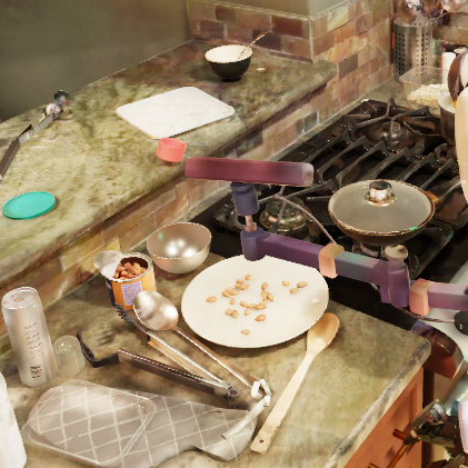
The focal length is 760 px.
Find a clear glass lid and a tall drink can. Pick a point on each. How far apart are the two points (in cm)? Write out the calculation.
Clear glass lid: pixel (366, 200), depth ~ 142.5 cm
Tall drink can: pixel (30, 341), depth ~ 115.2 cm
Difference in the image plane ~ 55.9 cm
Depth difference = 142.5 - 115.2 = 27.3 cm
Distance = sqrt(difference in the image plane**2 + depth difference**2) = sqrt(55.9**2 + 27.3**2) = 62.2 cm
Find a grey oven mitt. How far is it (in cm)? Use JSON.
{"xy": [195, 419], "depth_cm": 110.5}
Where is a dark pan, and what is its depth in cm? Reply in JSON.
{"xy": [432, 195], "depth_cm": 148.1}
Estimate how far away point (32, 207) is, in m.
1.355
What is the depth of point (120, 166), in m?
1.489
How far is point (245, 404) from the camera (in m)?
1.142
